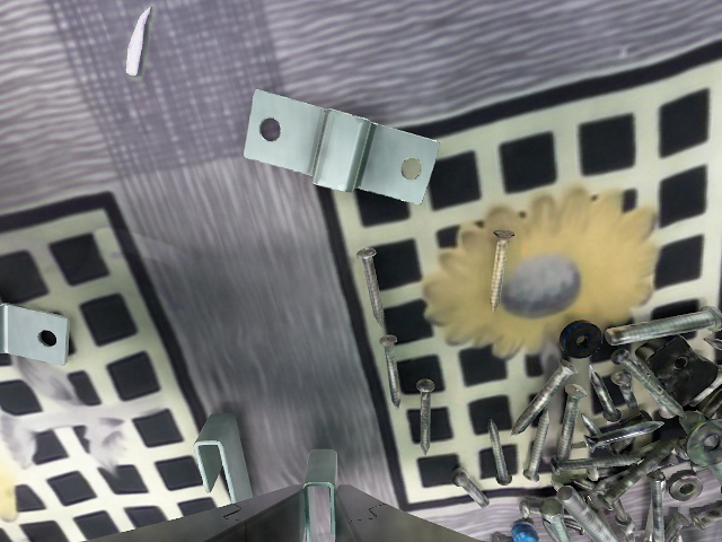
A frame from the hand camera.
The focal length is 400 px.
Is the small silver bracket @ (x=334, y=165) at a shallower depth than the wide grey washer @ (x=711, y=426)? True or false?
True.
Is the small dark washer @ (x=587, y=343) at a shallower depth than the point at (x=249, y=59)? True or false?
False.
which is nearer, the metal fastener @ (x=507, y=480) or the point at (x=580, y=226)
Between the point at (x=580, y=226) and the metal fastener @ (x=507, y=480), the nearer to the camera turns out to be the point at (x=580, y=226).
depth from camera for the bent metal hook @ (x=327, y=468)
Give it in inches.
The bent metal hook @ (x=327, y=468) sits 5 in from the camera.
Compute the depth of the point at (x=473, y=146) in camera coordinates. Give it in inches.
The point at (x=473, y=146) is at a depth of 4 in.
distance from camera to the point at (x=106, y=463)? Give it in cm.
The point at (x=106, y=463) is at a depth of 14 cm.
